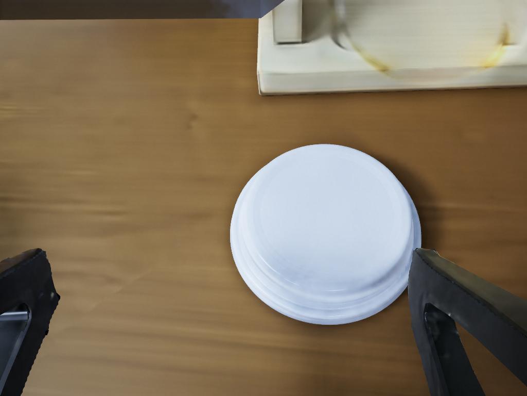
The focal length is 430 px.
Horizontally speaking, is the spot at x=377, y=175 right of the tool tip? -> Yes.
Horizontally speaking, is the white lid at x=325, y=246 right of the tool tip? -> Yes.
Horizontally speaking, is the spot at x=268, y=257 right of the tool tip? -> Yes.
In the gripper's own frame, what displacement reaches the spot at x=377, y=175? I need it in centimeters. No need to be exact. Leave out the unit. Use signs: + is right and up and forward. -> (6, -1, 7)
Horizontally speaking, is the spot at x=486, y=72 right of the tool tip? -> Yes.
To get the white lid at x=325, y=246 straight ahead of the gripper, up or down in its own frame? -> down
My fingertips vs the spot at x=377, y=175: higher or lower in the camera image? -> Lower.
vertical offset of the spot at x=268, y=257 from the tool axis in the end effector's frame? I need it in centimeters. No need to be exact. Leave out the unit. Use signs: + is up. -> -3
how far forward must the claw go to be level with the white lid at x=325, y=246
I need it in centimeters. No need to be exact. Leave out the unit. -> 5
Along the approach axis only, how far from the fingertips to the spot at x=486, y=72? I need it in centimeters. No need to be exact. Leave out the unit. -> 13
